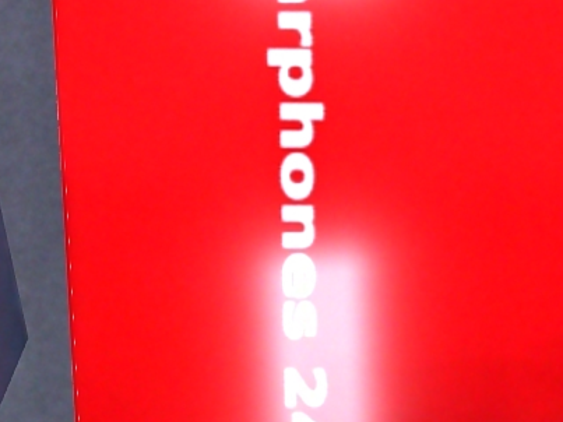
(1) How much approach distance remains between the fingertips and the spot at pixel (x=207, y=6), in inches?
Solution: Roughly 0.3in.
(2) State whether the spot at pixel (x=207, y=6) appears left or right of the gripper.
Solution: Left.
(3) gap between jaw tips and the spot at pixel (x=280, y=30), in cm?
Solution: Roughly 2.8cm.
